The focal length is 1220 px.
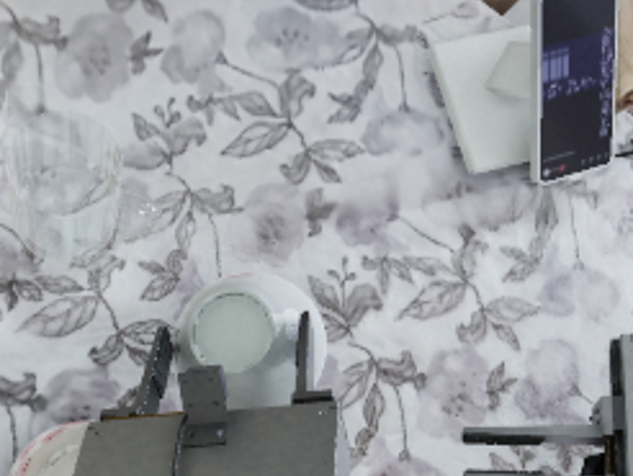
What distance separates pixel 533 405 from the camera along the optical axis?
97.0 centimetres

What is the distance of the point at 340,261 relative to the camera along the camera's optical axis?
97.4 cm

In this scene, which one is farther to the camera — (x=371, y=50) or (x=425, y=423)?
(x=371, y=50)

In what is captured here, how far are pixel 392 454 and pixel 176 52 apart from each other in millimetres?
365

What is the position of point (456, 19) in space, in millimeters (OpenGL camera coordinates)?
(118, 184, -1056)

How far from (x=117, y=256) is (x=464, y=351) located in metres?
0.283

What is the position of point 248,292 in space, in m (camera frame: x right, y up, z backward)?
(-0.047, -0.038, -0.849)

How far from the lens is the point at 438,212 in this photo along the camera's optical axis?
1.002 m

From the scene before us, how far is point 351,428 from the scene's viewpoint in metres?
0.936

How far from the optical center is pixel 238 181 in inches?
38.42

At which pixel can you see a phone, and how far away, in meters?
(567, 32), 0.963 meters

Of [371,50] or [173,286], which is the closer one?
[173,286]

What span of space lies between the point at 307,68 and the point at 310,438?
388 mm

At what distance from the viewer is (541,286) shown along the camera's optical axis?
1001 mm

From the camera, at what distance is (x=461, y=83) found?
1.023 meters

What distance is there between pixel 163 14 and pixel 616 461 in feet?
1.645

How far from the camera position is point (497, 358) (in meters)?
0.976

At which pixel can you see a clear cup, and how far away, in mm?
(88,171), 938 mm

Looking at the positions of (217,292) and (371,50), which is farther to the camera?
(371,50)
